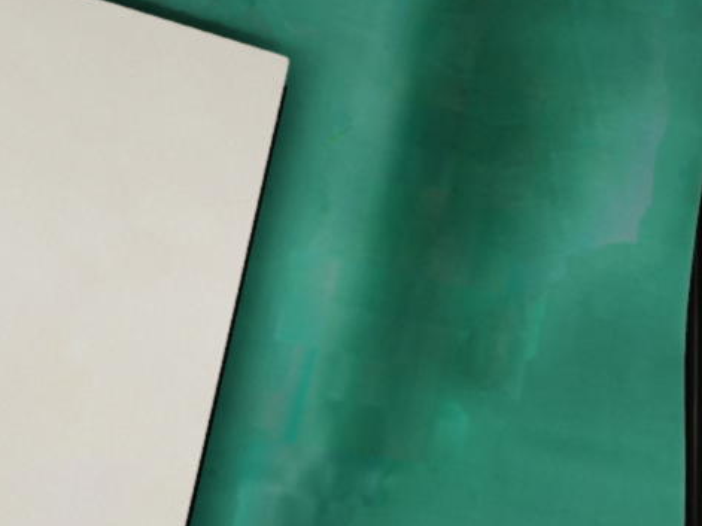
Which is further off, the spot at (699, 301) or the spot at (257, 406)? The spot at (699, 301)
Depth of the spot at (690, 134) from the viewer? Approximately 16.1cm
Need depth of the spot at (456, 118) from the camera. Approximately 15.6cm
